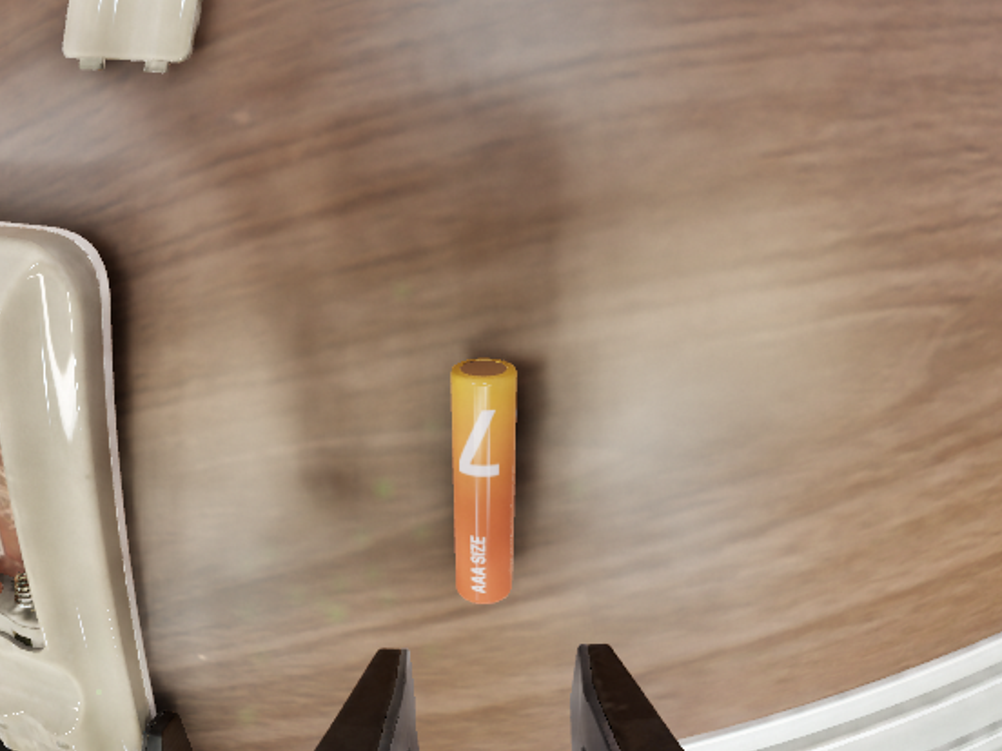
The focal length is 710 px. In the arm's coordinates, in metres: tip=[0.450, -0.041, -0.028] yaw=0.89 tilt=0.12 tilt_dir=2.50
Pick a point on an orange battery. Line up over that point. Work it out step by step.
Orange battery: pixel (485, 414)
Where the gripper would land: (491, 584)
Error right in the picture ≈ 0.000 m
Error up in the picture ≈ 0.032 m
Picture right, in the arm's axes = (cos(yaw), sin(yaw)) = (cos(0.89), sin(0.89)) = (0.629, 0.777)
Picture up, in the arm's axes = (-sin(yaw), cos(yaw)) = (-0.777, 0.629)
Move = error right · picture right + error up · picture up = 0.000 · (0.629, 0.777) + 0.032 · (-0.777, 0.629) = (-0.025, 0.020) m
Goal = tip + move = (0.450, -0.041) + (-0.025, 0.020) = (0.425, -0.021) m
Distance to move = √((-0.025)² + 0.020²) = 0.032 m
Lined up before moving (within 0.02 m)? 0.032 ≥ 0.02, so no
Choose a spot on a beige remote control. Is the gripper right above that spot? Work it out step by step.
Beige remote control: pixel (9, 450)
Where the gripper would land: (491, 584)
Error right in the picture ≈ -0.076 m
Error up in the picture ≈ 0.032 m
Picture right, in the arm's axes = (cos(yaw), sin(yaw)) = (cos(0.89), sin(0.89)) = (0.629, 0.777)
Picture up, in the arm's axes = (-sin(yaw), cos(yaw)) = (-0.777, 0.629)
Move = error right · picture right + error up · picture up = -0.076 · (0.629, 0.777) + 0.032 · (-0.777, 0.629) = (-0.073, -0.039) m
Goal = tip + move = (0.450, -0.041) + (-0.073, -0.039) = (0.377, -0.080) m
Distance to move = √((-0.073)² + (-0.039)²) = 0.083 m
Lined up (within 0.02 m)? 0.083 ≥ 0.02, so no
